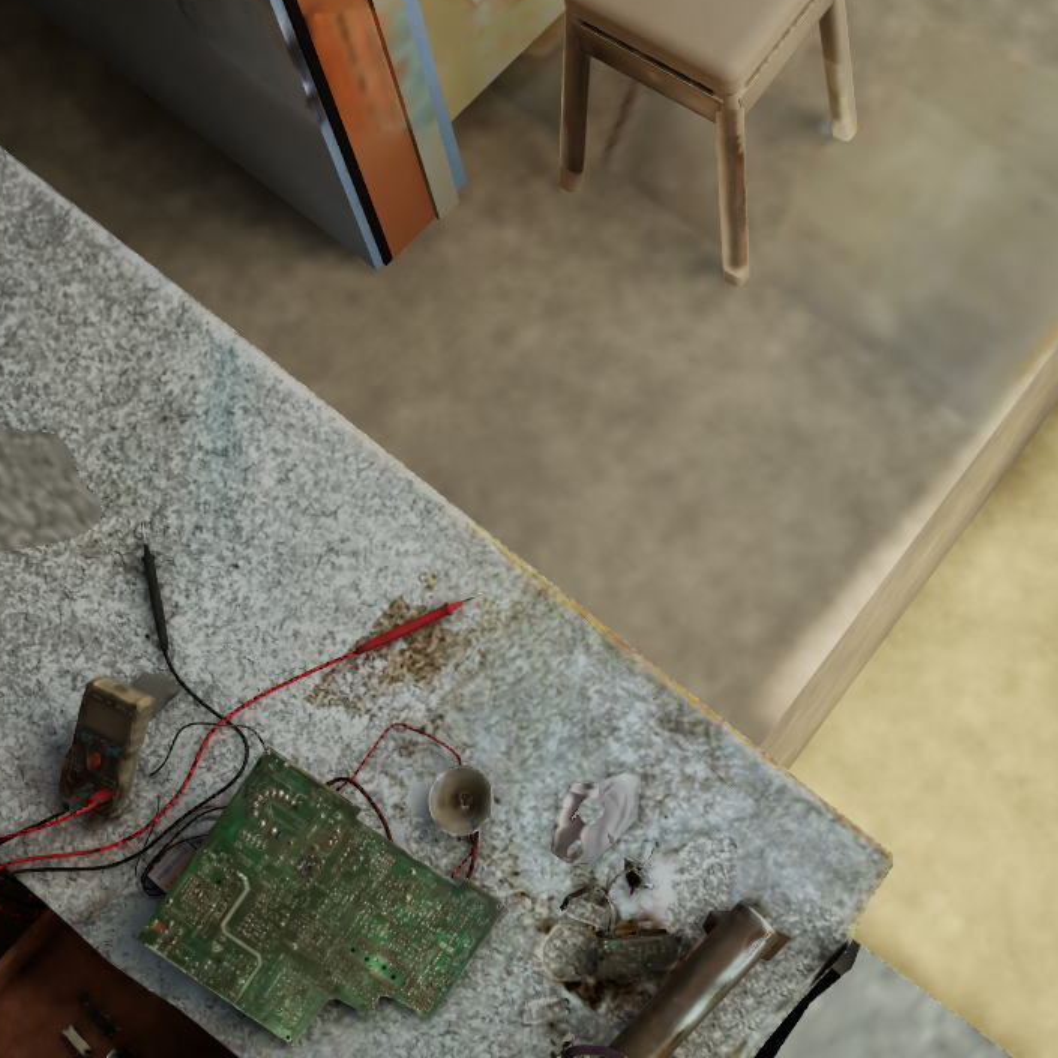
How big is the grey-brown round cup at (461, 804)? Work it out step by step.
Physical size ≈ 5.8 cm
Edge pixels: (461, 765), (461, 835)
Size in pixels = 835 − 765 = 70 px
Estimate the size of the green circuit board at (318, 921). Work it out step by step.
Physical size ≈ 23.9 cm
Edge pixels: (201, 843), (442, 1003)
Size in pixels = √((442 − 201)² + (1003 − 843)²) = 289 px
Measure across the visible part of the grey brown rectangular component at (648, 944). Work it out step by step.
Physical size ≈ 7.0 cm
Edge pixels: (597, 949), (681, 941)
Size in pixels = √((681 − 597)² + (949 − 941)²) = 84 px
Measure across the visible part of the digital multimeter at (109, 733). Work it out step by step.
Physical size ≈ 10.8 cm
Edge pixels: (84, 786), (138, 676)
Size in pixels = √((138 − 84)² + (786 − 676)²) = 123 px
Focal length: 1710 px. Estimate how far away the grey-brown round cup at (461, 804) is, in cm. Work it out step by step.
Depth = focal length × physical size ÷ size in pixels = 1710 × 5.8 ÷ 70 = 141.7 cm
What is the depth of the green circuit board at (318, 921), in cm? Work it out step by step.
Depth = focal length × physical size ÷ size in pixels = 1710 × 23.9 ÷ 289 = 141.4 cm
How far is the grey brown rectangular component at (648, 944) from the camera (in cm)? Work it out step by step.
Depth = focal length × physical size ÷ size in pixels = 1710 × 7.0 ÷ 84 = 142.5 cm
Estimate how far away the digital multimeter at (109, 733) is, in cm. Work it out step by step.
Depth = focal length × physical size ÷ size in pixels = 1710 × 10.8 ÷ 123 = 150.1 cm
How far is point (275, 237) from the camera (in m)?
2.60
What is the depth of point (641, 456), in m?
2.42
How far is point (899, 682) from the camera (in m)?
2.73
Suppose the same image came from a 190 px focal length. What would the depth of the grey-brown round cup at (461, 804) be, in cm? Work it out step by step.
Depth = focal length × physical size ÷ size in pixels = 190 × 5.8 ÷ 70 = 15.7 cm
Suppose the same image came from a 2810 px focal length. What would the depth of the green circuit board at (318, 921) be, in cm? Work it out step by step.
Depth = focal length × physical size ÷ size in pixels = 2810 × 23.9 ÷ 289 = 232.4 cm
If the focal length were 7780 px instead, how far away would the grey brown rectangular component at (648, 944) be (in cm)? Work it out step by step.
Depth = focal length × physical size ÷ size in pixels = 7780 × 7.0 ÷ 84 = 648.3 cm
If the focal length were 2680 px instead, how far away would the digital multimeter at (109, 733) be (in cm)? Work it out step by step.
Depth = focal length × physical size ÷ size in pixels = 2680 × 10.8 ÷ 123 = 235.3 cm
